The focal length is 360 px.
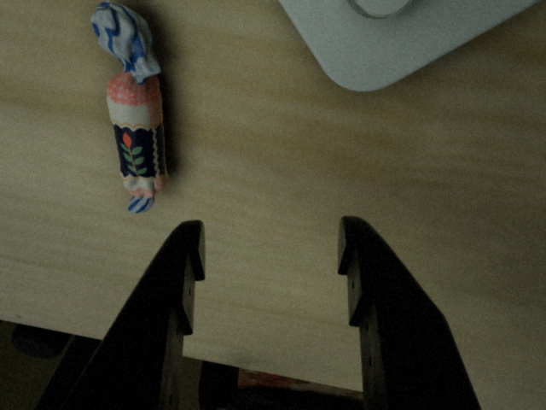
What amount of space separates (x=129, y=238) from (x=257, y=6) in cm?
10.2

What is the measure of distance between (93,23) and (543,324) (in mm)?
192

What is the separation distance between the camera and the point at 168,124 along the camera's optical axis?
0.109 m

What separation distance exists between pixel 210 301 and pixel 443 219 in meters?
0.108

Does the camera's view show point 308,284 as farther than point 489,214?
Yes

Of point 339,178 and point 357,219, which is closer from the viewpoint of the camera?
point 357,219

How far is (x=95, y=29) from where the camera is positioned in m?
0.085

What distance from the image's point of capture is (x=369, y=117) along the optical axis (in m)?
0.100

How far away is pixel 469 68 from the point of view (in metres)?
0.088

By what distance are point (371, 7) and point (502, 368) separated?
0.190 m

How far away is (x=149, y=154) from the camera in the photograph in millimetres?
102

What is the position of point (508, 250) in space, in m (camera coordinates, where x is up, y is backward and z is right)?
(-0.016, -0.127, 0.082)

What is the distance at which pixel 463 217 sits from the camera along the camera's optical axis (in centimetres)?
11.9

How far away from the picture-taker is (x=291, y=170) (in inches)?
4.52

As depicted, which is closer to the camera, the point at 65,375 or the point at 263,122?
the point at 263,122

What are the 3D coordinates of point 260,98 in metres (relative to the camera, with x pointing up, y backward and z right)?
(0.029, -0.100, -0.003)

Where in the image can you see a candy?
(143, 182)

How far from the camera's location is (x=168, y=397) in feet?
0.179
